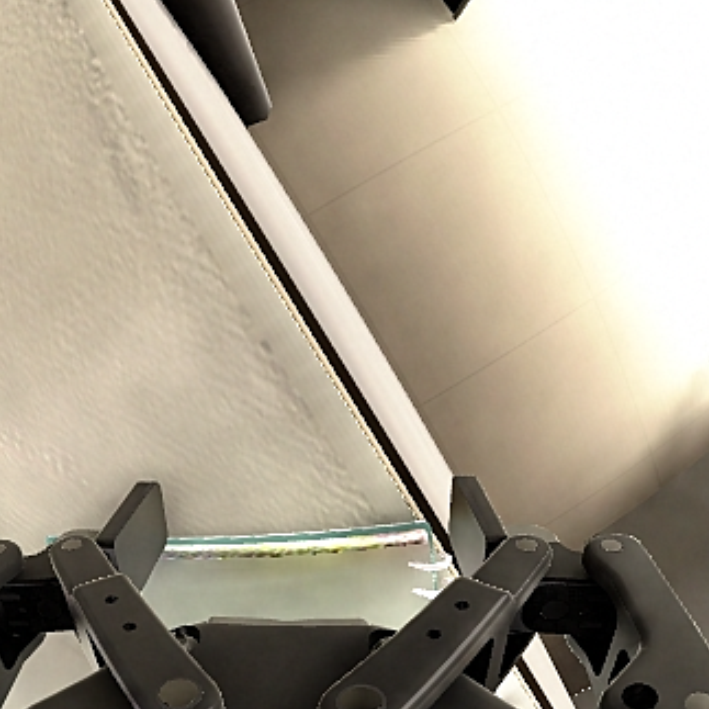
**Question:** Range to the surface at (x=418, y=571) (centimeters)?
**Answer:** about 14.9 cm

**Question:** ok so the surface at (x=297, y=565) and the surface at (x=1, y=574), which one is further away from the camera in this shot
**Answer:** the surface at (x=297, y=565)

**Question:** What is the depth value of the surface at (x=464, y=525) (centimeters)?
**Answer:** about 13.3 cm

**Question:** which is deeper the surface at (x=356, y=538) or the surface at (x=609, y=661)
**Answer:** the surface at (x=356, y=538)

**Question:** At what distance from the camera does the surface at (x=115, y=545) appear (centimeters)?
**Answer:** about 11.0 cm

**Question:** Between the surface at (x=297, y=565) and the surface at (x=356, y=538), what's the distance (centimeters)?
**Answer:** about 1.9 cm

